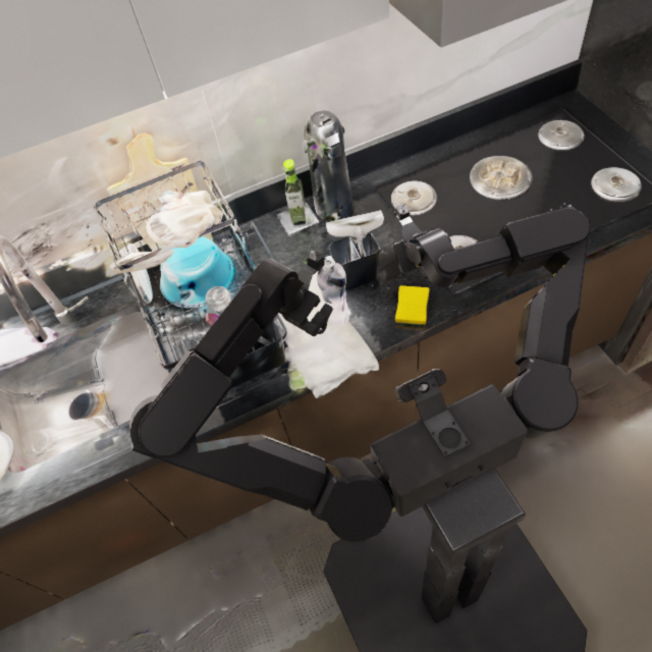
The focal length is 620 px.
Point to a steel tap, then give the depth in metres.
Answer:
(26,314), 1.368 metres

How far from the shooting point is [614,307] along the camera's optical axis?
7.108 feet

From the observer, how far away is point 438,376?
1139mm

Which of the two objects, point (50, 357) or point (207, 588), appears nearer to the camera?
point (50, 357)

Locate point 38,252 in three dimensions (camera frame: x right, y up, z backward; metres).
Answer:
(-0.765, 0.196, -1.656)

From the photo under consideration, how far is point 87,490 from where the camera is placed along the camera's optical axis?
4.732ft

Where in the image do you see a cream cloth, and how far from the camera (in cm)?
[193,215], 143.4 cm

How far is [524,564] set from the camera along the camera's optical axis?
73.91 inches

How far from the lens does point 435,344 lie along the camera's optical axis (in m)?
1.81

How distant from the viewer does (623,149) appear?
1.86 metres

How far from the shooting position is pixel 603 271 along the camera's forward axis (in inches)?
75.43

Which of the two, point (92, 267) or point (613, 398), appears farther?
point (613, 398)

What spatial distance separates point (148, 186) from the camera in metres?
1.60

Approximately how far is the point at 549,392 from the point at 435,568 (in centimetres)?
53.0

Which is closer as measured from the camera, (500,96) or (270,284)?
(270,284)

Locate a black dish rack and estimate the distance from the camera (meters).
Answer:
(134, 262), 1.391 meters

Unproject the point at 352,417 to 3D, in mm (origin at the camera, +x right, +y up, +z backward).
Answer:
(84, -284, -1937)

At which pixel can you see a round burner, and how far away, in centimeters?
(610, 181), 176.9 centimeters

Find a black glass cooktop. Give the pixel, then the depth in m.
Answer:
(464, 214), 1.777 m

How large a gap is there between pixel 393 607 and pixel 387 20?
1.63 m

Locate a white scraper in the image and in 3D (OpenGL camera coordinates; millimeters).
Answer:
(361, 231), at (91, 244, -1610)

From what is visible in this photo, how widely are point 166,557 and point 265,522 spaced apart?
1.224 feet

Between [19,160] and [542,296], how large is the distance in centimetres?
120.3
